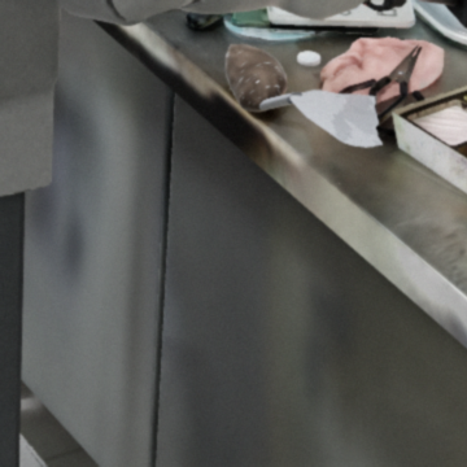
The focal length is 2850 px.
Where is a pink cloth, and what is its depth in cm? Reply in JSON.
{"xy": [365, 55], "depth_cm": 306.0}
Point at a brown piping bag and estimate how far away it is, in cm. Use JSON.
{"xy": [265, 71], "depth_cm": 296.4}
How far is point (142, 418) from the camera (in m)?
3.394
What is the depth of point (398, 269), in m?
2.786
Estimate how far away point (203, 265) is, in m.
3.168
